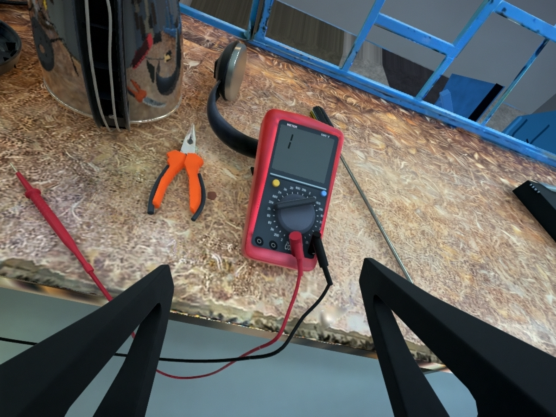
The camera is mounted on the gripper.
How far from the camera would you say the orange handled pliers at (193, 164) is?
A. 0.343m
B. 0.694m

A

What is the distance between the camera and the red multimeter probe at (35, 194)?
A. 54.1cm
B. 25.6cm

B

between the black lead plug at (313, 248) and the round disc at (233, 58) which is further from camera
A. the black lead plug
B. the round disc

B

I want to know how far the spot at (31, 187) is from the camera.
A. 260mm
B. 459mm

A

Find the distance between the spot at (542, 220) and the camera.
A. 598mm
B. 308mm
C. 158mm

A

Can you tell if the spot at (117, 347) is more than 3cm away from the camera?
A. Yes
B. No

A

